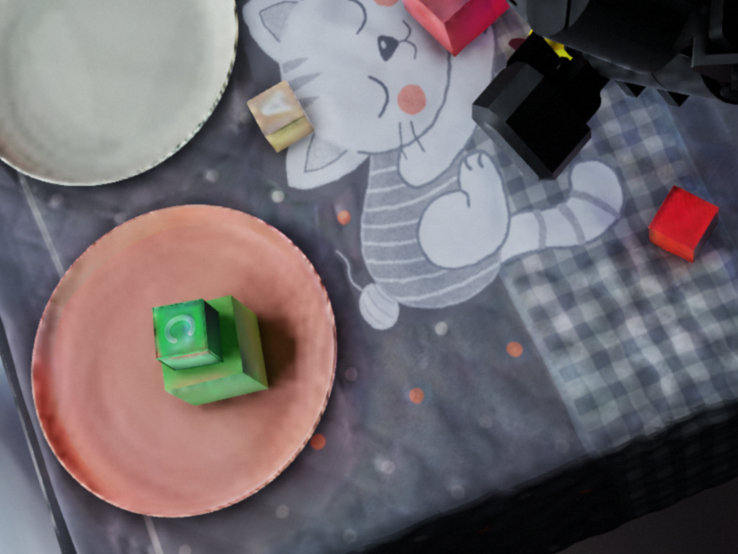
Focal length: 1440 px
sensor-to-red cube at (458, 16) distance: 89.8 cm.
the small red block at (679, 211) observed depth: 85.0 cm.
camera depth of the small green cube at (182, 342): 83.1 cm.
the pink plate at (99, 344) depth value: 93.0 cm.
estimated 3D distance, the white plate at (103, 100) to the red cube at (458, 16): 25.3 cm.
